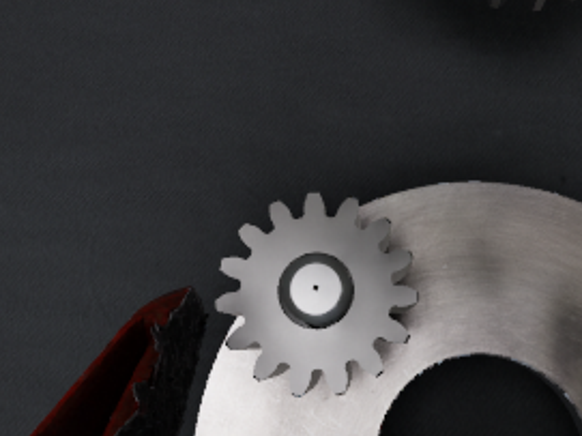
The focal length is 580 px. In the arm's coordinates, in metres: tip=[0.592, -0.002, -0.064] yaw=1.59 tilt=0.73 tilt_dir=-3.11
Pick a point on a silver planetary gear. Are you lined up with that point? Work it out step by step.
Silver planetary gear: pixel (359, 329)
Spot straight below the gripper: (403, 327)
Offset right in the picture ≈ -0.009 m
Offset up in the picture ≈ -0.001 m
Picture right, in the arm's axes = (cos(yaw), sin(yaw)) = (cos(1.59), sin(1.59)) = (-0.019, 1.000)
Picture up, in the arm's axes = (-sin(yaw), cos(yaw)) = (-1.000, -0.019)
Move = offset right × picture right + offset up × picture up = -0.009 × (-0.019, 1.000) + (-0.001) × (-1.000, -0.019) = (0.001, -0.009) m
New position = tip + move = (0.592, -0.002) + (0.001, -0.009) = (0.593, -0.011) m
Distance to move = √(0.001² + (-0.009)²) = 0.009 m
Lined up (within 0.02 m)? 0.009 < 0.02, so yes
